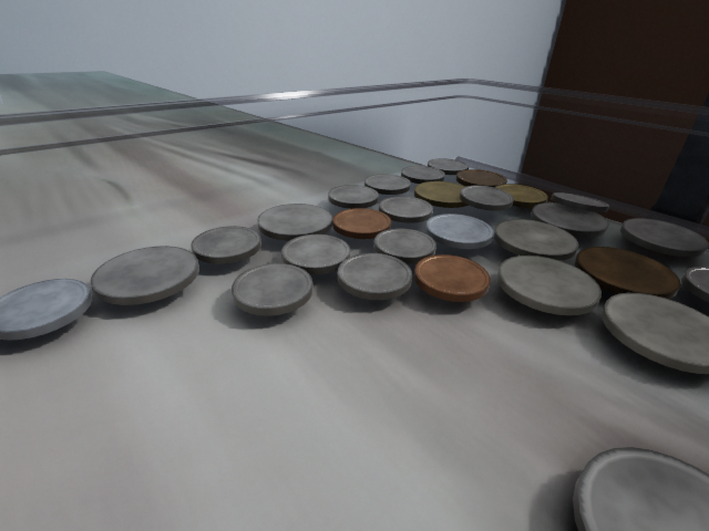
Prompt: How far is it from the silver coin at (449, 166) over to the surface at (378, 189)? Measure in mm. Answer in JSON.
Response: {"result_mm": 47}

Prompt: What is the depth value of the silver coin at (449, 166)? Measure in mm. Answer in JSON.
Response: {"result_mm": 176}

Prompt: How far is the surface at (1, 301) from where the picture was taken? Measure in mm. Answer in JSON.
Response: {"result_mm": 83}

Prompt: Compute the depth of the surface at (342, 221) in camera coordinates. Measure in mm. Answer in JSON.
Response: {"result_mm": 122}

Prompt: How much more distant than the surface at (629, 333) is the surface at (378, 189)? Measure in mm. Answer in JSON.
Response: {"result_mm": 68}

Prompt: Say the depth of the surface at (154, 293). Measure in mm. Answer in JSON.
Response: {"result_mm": 87}

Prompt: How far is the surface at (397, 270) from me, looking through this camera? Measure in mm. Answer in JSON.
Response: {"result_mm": 98}

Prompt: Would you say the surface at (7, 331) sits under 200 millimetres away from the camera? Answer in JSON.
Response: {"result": true}

